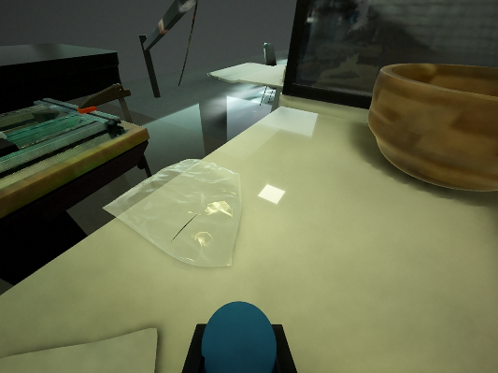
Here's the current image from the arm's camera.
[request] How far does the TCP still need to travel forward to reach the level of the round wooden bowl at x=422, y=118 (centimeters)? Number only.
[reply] 16.7
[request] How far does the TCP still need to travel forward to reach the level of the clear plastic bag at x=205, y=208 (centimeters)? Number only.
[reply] 14.4
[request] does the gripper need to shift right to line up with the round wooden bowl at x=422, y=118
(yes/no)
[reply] Yes.
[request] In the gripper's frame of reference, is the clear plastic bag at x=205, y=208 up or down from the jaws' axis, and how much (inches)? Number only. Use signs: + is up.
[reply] 1.7
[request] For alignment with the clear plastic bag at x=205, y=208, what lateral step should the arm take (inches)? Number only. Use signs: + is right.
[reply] -1.6
